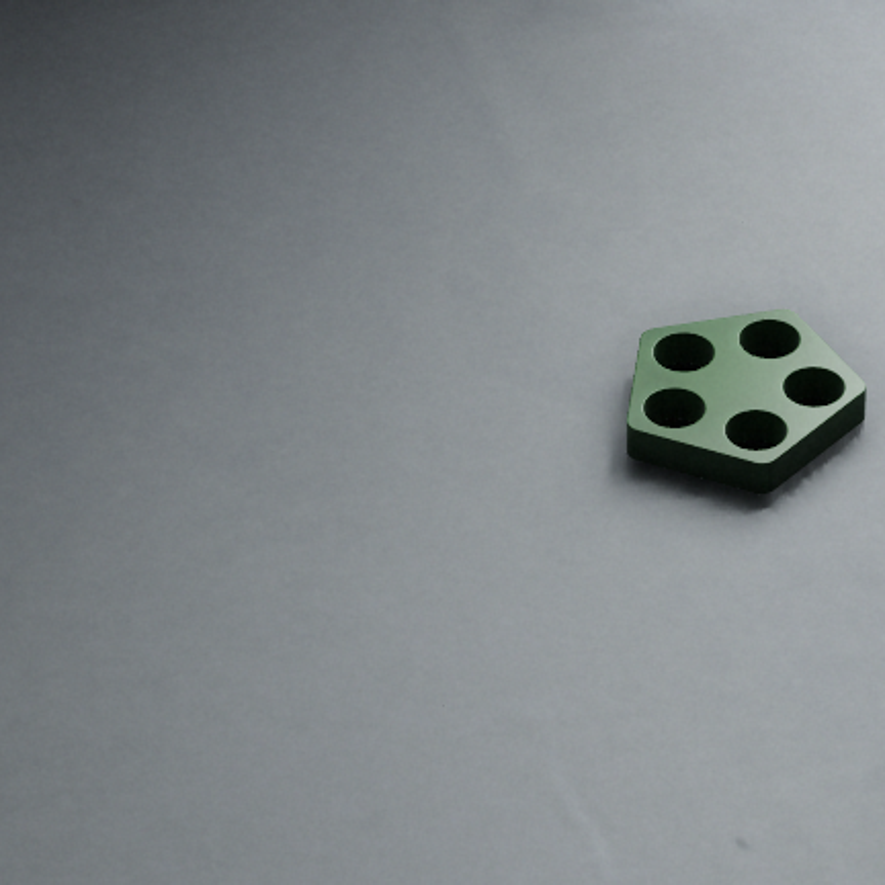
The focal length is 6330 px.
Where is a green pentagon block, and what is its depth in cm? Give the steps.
Position in the image: (771, 388)
Endpoints: (628, 401), (866, 401)
Span in pixels = 866 - 628 = 238 px
Real span ≈ 5.0 cm
Distance from the camera = focal length * real span / span in pixels = 6330 * 5.0 / 238 = 133.0 cm
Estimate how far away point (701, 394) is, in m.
1.323
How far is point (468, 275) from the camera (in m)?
1.366
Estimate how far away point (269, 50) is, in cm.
142.7
